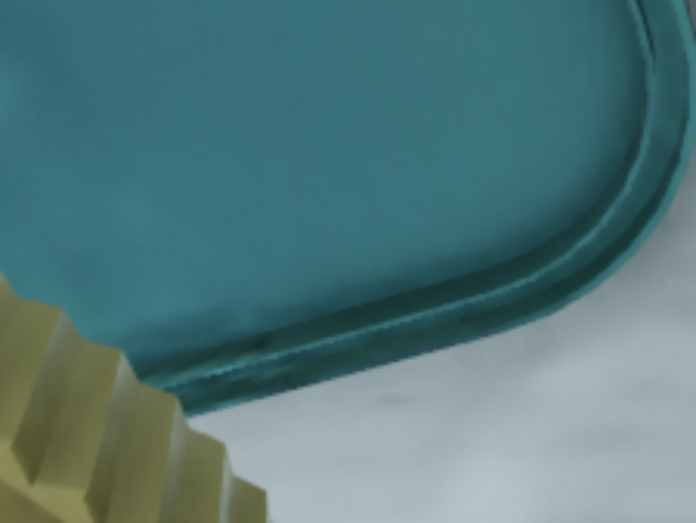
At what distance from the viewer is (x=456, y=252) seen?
0.310m

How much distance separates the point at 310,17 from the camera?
28.5 cm

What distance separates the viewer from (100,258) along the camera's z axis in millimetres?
321

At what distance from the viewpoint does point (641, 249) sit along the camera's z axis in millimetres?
307

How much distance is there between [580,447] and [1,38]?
129 millimetres

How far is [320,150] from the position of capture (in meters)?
0.300

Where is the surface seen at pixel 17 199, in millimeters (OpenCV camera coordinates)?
(-57, -11, 315)

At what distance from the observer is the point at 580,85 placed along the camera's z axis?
0.286m

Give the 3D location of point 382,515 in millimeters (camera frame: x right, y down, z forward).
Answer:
(7, 50, 355)

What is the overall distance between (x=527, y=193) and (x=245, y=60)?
51 mm

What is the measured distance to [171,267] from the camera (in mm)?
320

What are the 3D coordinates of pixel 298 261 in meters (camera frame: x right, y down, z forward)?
(-0.009, 0.000, 0.315)

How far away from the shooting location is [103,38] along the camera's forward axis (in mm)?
292

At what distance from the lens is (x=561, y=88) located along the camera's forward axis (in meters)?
0.287
